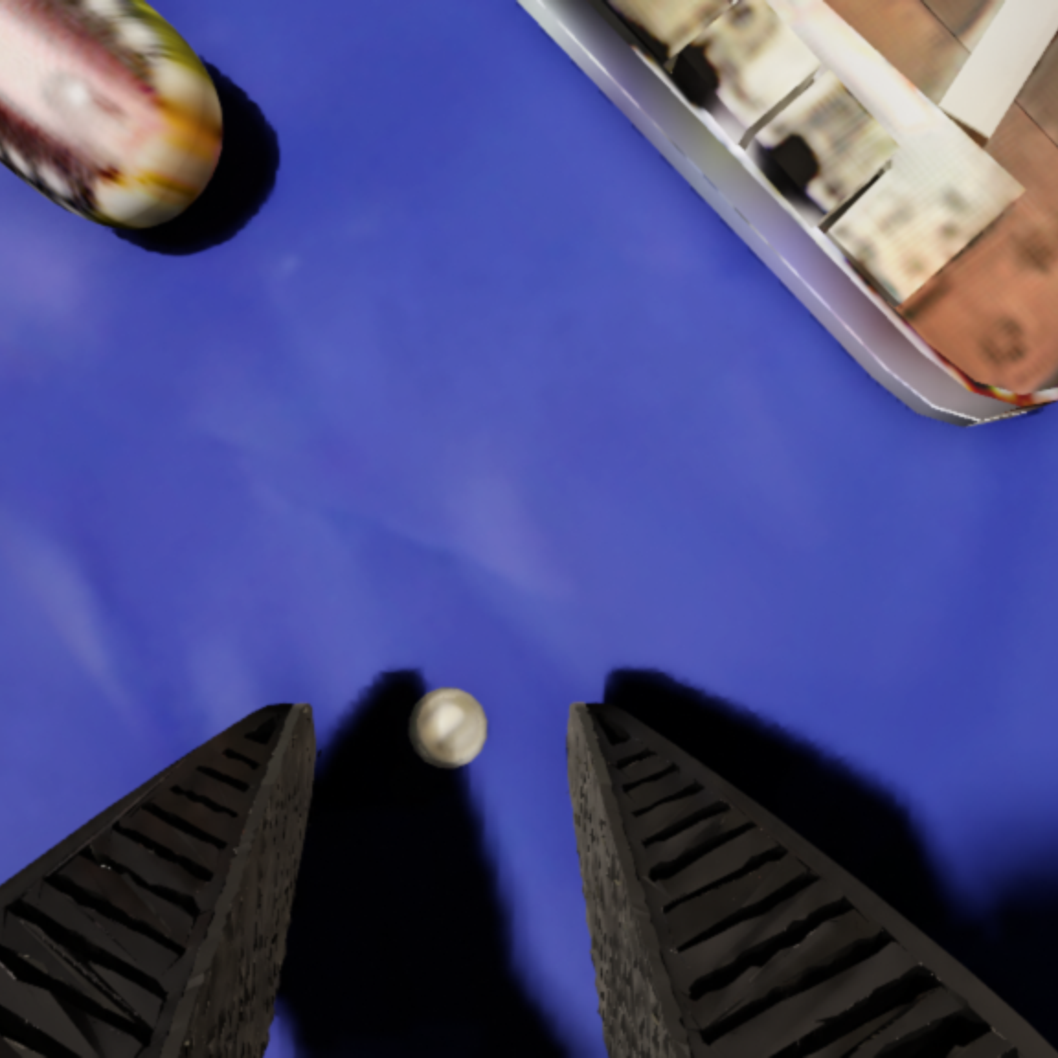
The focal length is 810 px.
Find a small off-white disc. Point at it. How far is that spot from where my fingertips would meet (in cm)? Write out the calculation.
Where the fingertips would meet: at (440, 720), depth ≈ 9.4 cm
Small off-white disc: at (432, 719), depth ≈ 11.8 cm
Ahead = object depth − fingertip depth = 11.8 − 9.4 = 2.4 cm
Right of the fingertips ≈ -0.2 cm
Down from the fingertips ≈ 0.6 cm
Straight-line distance = √(ahead² + right² + down²) = √(2.4² + (-0.2)² + 0.6²) = 2.5 cm
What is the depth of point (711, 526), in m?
0.12
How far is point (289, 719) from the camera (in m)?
0.09
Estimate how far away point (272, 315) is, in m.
0.13
